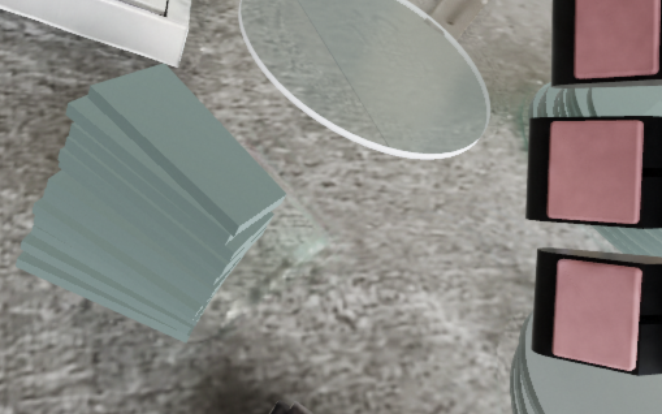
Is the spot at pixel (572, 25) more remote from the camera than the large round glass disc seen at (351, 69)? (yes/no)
No.
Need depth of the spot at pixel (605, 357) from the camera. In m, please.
0.156 m.
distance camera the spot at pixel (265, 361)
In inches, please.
9.8 in.
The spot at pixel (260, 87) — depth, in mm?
348 mm.
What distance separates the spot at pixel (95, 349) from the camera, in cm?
22.3 cm.
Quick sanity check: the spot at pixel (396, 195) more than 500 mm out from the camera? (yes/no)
No.
